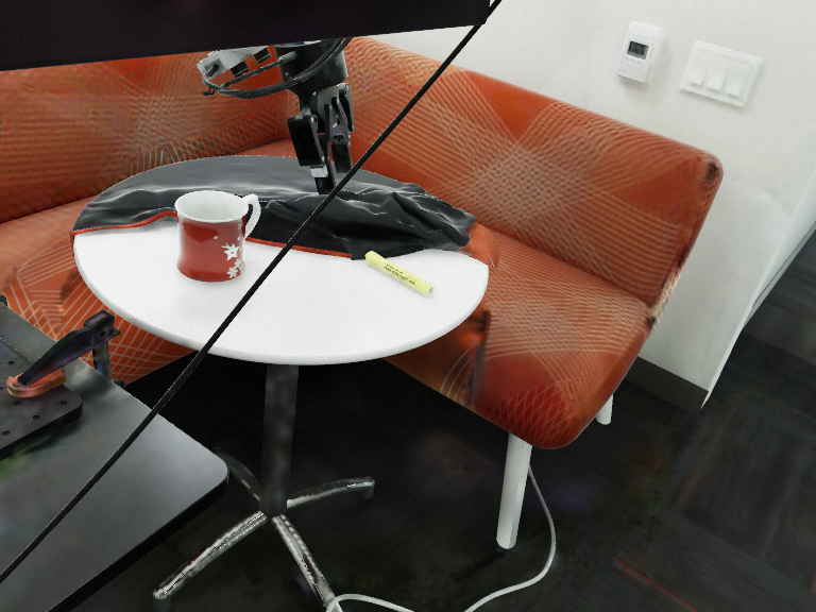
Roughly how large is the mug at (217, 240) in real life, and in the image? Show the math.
Actual size ~ 12.7 cm
Edges: (217, 191), (217, 282)
Size in pixels = 282 - 191 = 91 px
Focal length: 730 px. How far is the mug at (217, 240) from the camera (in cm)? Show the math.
Distance = focal length * actual size / size in pixels = 730 * 12.7 / 91 = 101.9 cm
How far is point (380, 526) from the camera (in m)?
1.558
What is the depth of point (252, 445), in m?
1.699
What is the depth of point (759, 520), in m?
1.742
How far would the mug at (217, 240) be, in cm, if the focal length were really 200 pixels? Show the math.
Distance = focal length * actual size / size in pixels = 200 * 12.7 / 91 = 27.9 cm
